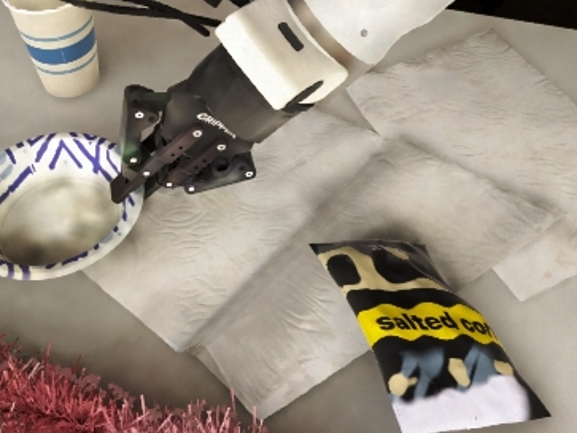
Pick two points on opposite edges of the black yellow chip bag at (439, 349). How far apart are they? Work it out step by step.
True size ≈ 15.1 cm
Edges: (386, 240), (478, 428)
Size in pixels = sqrt((478 - 386)^2 + (428 - 240)^2) = 209 px
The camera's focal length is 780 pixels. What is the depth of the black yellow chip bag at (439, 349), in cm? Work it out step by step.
Depth = focal length * true size / size in pixels = 780 * 15.1 / 209 = 56.4 cm
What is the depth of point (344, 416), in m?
0.549
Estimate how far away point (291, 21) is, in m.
0.487
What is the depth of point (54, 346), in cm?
60.5
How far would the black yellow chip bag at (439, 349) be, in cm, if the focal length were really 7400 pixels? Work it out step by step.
Depth = focal length * true size / size in pixels = 7400 * 15.1 / 209 = 534.6 cm
